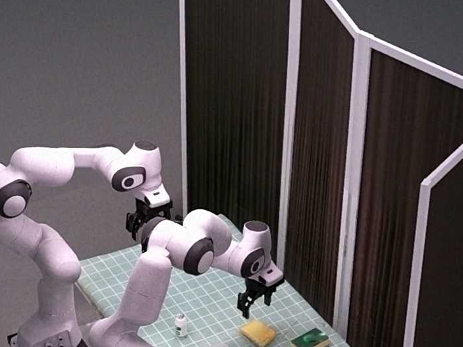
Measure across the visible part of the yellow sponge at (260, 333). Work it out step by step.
True span ≈ 9.7 cm
Edges: (246, 324), (270, 340)
Span in pixels = √((270 − 246)² + (340 − 324)²) = 29 px
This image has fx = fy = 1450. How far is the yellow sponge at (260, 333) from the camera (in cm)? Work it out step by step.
Depth = focal length × true span / span in pixels = 1450 × 9.7 / 29 = 485.0 cm
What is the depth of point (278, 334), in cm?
461.0
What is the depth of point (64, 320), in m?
4.478
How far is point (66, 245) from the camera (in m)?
4.351
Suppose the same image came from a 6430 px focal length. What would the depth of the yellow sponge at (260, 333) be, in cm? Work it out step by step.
Depth = focal length × true span / span in pixels = 6430 × 9.7 / 29 = 2150.7 cm
